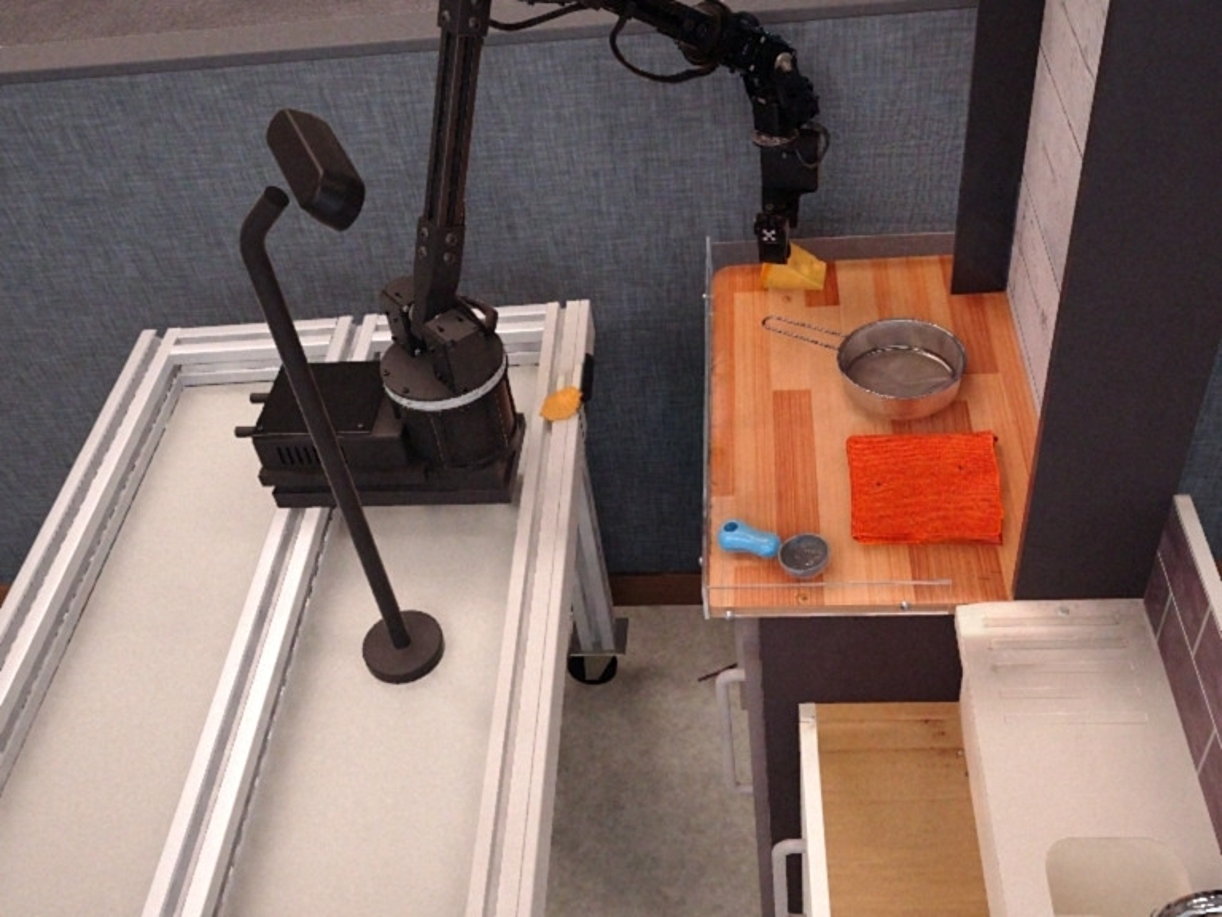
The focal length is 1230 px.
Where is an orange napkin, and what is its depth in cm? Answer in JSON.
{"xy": [898, 492], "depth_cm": 89.6}
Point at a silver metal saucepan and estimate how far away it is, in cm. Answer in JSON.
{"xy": [920, 379], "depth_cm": 99.0}
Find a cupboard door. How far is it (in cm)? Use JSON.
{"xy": [813, 809], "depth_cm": 86.1}
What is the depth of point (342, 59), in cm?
108.7
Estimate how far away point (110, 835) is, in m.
0.825
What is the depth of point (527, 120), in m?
1.115
